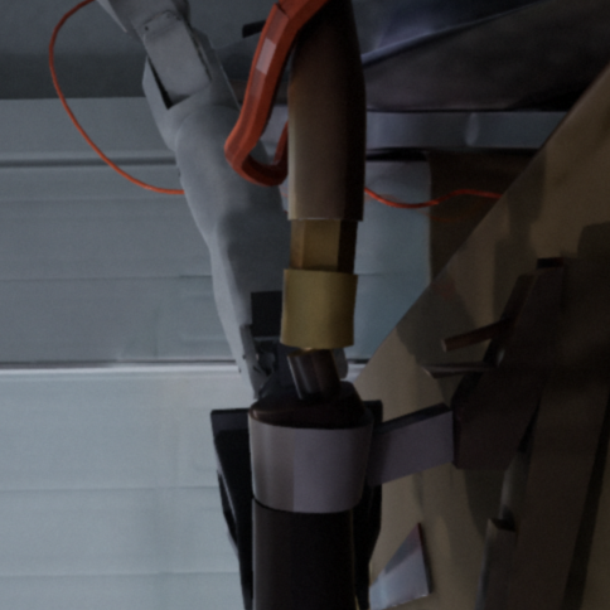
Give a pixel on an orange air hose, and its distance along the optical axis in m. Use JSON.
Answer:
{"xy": [293, 19], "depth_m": 0.121}

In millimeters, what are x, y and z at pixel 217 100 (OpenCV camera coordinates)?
(-100, -232, 489)

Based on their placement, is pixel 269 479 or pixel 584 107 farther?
pixel 584 107

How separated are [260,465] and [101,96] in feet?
5.67

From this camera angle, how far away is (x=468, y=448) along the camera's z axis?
5.37 inches

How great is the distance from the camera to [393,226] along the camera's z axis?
1.00 meters

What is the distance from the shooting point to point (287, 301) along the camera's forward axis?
13.7cm

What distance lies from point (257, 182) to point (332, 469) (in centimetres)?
12.9

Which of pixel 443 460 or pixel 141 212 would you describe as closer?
pixel 443 460

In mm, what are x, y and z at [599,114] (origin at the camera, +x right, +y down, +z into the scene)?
(105, -67, 152)

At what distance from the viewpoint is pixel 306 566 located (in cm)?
13.6

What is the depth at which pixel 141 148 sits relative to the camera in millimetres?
1055

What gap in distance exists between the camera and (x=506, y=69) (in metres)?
0.91

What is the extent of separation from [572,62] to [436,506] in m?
0.97

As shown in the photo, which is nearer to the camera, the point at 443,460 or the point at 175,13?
the point at 443,460

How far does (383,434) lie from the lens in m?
0.14

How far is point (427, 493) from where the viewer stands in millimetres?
350
